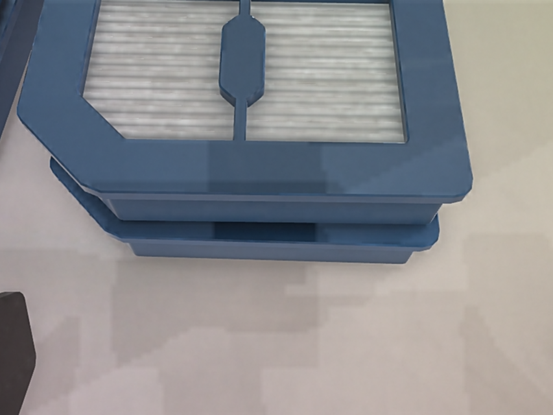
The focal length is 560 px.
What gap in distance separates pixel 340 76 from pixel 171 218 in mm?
46

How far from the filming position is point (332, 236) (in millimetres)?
118

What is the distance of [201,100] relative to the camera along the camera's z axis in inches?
4.45

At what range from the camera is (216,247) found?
128 mm

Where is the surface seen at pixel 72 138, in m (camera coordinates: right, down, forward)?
(-0.038, -0.013, 0.104)

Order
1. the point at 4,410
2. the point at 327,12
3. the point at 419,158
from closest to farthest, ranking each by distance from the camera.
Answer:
the point at 4,410 < the point at 419,158 < the point at 327,12

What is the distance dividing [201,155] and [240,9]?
3.7 centimetres

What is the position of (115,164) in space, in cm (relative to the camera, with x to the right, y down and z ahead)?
(-3.0, -0.8, 10.2)

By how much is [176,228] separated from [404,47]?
0.200 ft

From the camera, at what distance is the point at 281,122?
111 millimetres

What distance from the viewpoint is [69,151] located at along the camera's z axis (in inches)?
4.05

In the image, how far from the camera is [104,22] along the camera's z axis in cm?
12.2

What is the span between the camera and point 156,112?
0.112 meters

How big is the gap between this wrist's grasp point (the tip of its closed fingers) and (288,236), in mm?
29

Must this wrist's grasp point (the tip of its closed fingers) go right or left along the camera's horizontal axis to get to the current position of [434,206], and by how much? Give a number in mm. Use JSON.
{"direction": "right", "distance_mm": 27}

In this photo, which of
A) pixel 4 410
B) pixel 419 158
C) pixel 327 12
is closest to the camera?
pixel 4 410

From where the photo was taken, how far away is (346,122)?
111 mm

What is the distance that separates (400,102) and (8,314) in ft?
0.264

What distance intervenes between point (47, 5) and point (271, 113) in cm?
5.4

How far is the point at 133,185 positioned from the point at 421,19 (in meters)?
0.070

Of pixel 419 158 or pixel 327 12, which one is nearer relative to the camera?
pixel 419 158

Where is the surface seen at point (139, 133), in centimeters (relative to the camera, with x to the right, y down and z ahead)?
(-2.7, -1.5, 10.9)

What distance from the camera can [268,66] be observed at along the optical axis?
4.61 inches

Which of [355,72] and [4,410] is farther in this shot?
[355,72]

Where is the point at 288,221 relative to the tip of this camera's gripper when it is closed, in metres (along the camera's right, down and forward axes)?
(-0.001, -0.015, 0.025)
